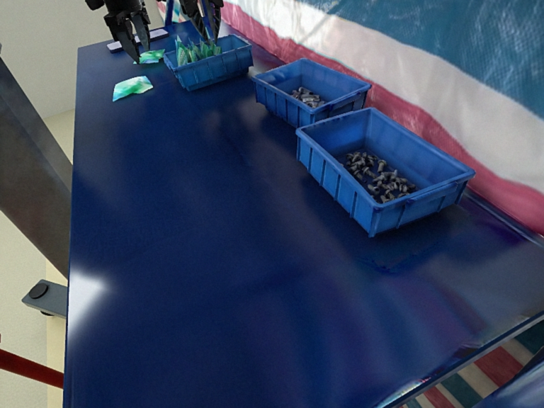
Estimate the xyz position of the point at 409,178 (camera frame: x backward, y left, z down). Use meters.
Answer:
(-0.345, -0.142, -0.027)

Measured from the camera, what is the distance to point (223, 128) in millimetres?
487

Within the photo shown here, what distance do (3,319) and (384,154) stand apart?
4.750ft

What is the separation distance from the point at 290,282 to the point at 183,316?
92 millimetres

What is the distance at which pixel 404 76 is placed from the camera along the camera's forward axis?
16.24 inches

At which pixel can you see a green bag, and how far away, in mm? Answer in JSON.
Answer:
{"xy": [147, 57], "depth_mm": 725}

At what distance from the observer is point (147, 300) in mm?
287

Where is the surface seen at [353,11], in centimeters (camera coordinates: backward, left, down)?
(-47.3, -11.6, -27.3)

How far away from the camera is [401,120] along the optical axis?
43.1 centimetres

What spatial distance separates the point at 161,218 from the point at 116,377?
163mm

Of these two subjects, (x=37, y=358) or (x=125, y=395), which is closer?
(x=125, y=395)

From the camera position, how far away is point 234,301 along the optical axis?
275mm

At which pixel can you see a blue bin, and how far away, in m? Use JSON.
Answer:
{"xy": [237, 60], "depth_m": 0.602}

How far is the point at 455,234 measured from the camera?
29.5cm

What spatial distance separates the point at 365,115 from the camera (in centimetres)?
37.9

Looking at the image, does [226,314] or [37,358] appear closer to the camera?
[226,314]

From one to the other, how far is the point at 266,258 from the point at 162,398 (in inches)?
5.22

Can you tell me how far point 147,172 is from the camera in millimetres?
430

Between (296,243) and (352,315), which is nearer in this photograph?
(352,315)
